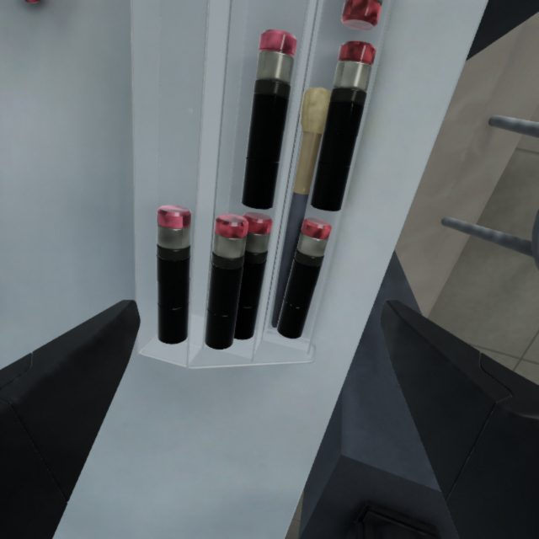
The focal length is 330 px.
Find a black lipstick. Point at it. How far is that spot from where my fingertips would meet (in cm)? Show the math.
Where the fingertips would meet: pixel (260, 312), depth ≈ 11.6 cm
Black lipstick: pixel (258, 184), depth ≈ 17.2 cm
Forward = object depth − fingertip depth = 17.2 − 11.6 = 5.6 cm
Right of the fingertips ≈ -0.2 cm
Down from the fingertips ≈ -6.0 cm
Straight-line distance = √(forward² + right² + down²) = √(5.6² + (-0.2)² + (-6.0)²) = 8.2 cm
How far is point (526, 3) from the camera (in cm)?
48.0
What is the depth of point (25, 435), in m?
0.068
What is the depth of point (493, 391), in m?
0.067
